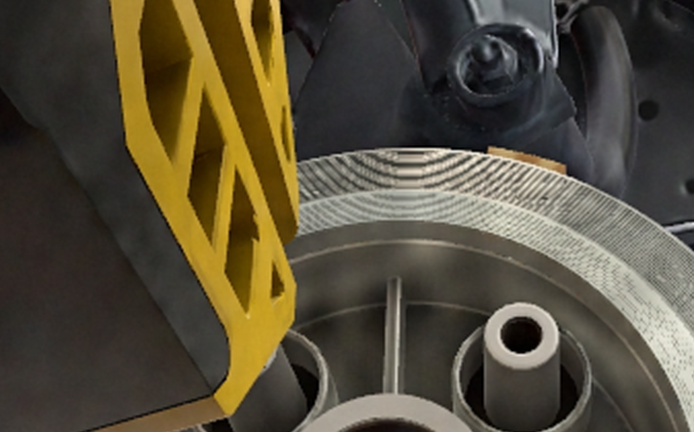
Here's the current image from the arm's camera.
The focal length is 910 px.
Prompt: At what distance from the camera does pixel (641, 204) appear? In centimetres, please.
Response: 37.4

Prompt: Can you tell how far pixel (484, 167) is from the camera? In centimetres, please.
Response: 13.8

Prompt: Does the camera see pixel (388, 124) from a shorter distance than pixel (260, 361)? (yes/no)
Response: No

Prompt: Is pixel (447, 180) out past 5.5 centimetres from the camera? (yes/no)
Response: Yes

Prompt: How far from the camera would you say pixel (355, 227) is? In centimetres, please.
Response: 13.4

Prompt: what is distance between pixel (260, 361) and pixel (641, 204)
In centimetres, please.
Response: 31.8

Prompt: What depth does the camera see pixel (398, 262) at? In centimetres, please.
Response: 14.0

